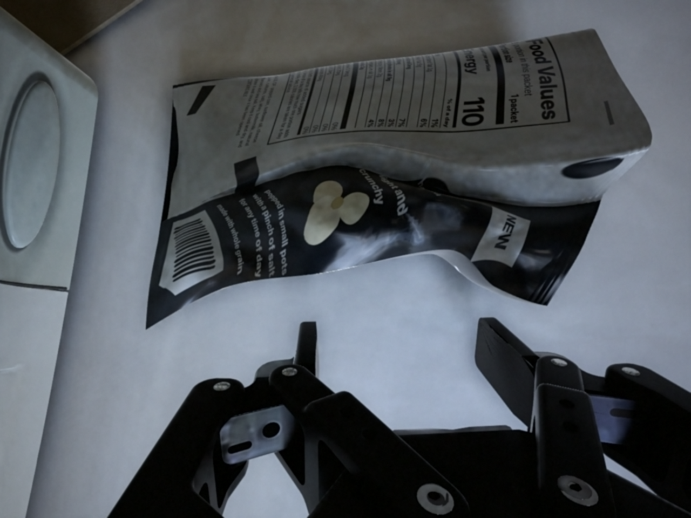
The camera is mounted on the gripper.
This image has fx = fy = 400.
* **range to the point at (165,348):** 0.19 m
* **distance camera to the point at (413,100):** 0.14 m
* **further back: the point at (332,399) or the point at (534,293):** the point at (534,293)
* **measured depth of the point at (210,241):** 0.14 m
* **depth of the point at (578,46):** 0.14 m
